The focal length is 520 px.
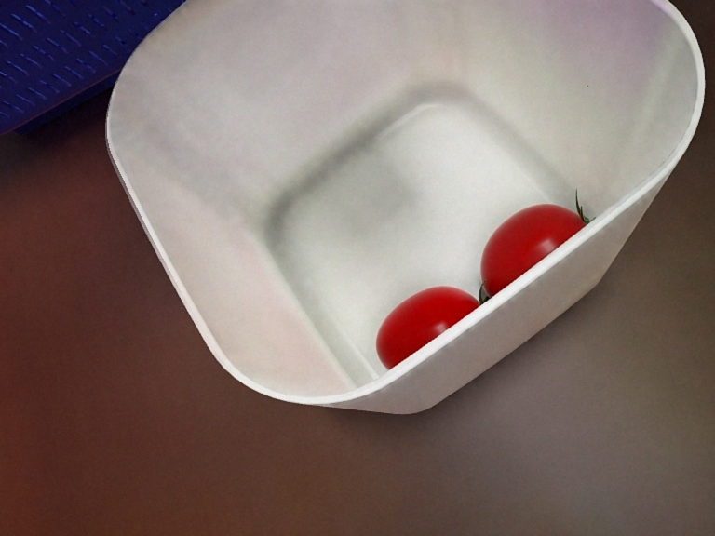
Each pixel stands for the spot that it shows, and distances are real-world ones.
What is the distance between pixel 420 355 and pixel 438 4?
0.417 ft

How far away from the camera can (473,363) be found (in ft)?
0.439

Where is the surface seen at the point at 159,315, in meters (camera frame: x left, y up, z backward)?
(0.086, -0.021, -0.223)

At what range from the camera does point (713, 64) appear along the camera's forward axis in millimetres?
186

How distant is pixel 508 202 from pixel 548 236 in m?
0.040

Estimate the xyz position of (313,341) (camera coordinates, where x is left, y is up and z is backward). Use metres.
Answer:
(0.015, -0.024, -0.171)

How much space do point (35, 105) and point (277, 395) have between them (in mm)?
243

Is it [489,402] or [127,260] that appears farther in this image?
[127,260]

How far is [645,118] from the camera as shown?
118mm

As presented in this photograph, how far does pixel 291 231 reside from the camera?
0.210 m

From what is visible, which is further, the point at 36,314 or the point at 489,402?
the point at 36,314

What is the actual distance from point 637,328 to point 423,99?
0.383ft

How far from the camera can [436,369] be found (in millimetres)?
108

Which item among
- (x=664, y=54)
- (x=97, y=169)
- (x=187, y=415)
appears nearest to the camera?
(x=664, y=54)

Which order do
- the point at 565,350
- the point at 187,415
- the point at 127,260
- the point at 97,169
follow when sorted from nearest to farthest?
the point at 565,350 → the point at 187,415 → the point at 127,260 → the point at 97,169

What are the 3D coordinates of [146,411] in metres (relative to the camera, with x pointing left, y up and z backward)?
(0.086, -0.059, -0.211)

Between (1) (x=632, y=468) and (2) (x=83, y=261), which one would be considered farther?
(2) (x=83, y=261)

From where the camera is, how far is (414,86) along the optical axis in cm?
20.4

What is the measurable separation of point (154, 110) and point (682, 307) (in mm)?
173

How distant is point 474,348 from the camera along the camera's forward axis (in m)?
0.113

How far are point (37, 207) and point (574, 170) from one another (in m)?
0.255

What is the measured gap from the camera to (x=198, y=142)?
6.54 inches

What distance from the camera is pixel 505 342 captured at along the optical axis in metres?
0.137
